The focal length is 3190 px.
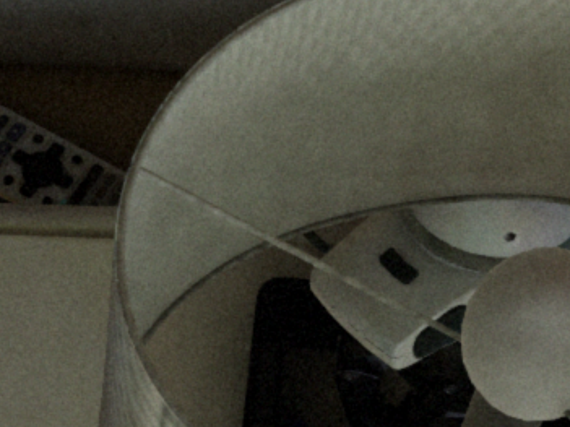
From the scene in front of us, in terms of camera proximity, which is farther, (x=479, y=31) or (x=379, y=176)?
(x=379, y=176)

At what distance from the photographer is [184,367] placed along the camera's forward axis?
1.687 metres

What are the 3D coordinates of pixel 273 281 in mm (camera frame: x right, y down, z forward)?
(-6, 35, 1658)

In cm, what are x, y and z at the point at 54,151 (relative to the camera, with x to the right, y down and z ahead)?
(-13.6, -3.6, 189.3)

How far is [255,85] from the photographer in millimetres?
1148

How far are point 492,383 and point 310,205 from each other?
0.192m

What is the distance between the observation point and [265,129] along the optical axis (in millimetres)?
1191

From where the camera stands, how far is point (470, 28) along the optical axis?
117.0cm

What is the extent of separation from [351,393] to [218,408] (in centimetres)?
13.2

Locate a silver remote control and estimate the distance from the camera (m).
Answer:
(33, 156), 1.893 m

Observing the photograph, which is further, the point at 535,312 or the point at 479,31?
the point at 479,31

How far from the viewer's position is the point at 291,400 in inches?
65.88

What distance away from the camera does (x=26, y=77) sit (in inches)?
76.50

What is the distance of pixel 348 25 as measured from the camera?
1.140 meters

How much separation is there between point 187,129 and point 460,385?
452mm

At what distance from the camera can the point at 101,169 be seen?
74.34 inches

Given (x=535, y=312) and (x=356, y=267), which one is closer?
(x=535, y=312)

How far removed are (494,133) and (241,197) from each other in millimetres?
105
